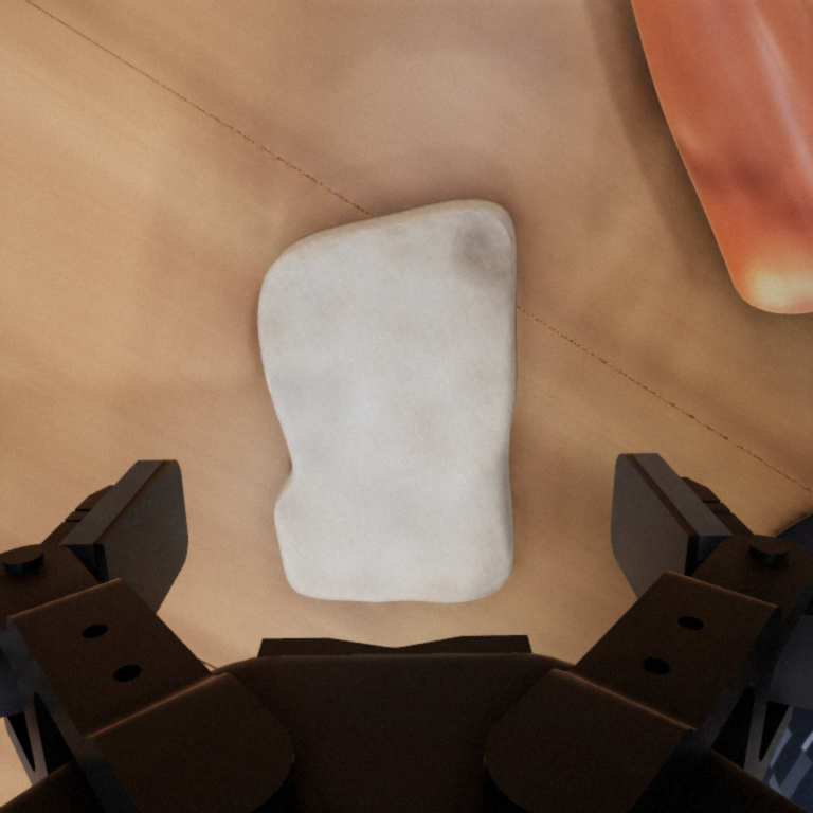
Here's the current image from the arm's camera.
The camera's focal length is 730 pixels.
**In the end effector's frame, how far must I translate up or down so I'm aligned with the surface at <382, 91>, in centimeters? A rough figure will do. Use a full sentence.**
The TCP, moving up or down in the end effector's frame to center on the surface at <382, 91>, needs to go 8 centimeters up.

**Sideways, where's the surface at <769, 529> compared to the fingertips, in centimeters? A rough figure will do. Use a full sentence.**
Lining my fingers up with the surface at <769, 529> takes a sideways move of 12 centimeters to the right.

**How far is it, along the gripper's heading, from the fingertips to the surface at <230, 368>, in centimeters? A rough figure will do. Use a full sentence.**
The fingertips would come level with the surface at <230, 368> after a forward move of 7 centimeters.

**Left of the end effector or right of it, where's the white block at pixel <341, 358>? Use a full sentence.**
Compared with the jaws, the white block at pixel <341, 358> is off to the left.

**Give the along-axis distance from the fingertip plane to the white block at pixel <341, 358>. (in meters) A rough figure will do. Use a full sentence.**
The remaining forward travel before the fingers are even with the white block at pixel <341, 358> is 0.04 meters.

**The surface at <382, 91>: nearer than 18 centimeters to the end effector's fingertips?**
yes

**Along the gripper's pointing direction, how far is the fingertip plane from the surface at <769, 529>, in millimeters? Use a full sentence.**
The gripper's remaining advance to be level with the surface at <769, 529> is 69 millimeters.

